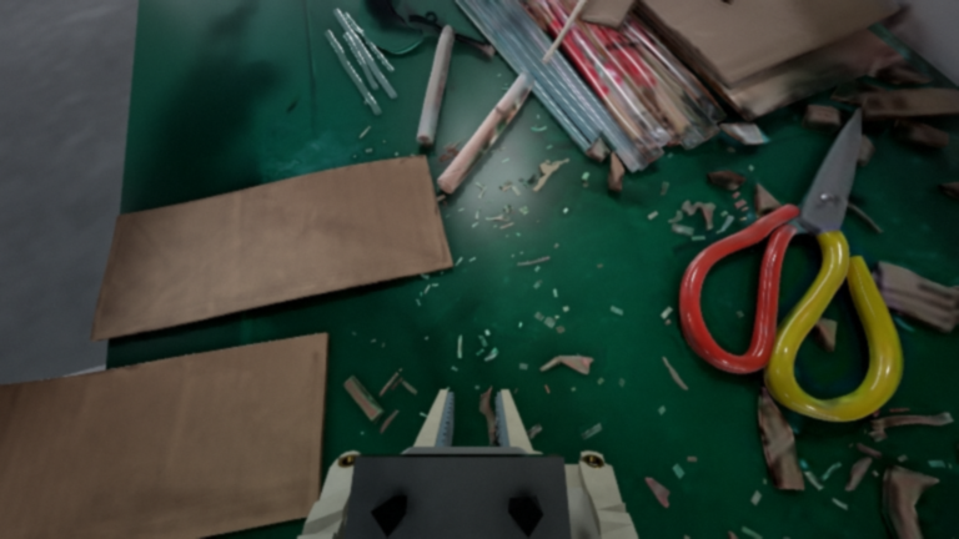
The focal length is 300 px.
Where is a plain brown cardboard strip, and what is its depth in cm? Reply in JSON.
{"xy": [359, 231], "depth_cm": 20.2}
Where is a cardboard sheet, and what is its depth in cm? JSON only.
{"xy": [845, 56], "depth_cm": 24.6}
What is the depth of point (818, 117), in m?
0.234
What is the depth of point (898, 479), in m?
0.155
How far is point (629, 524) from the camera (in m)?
0.071
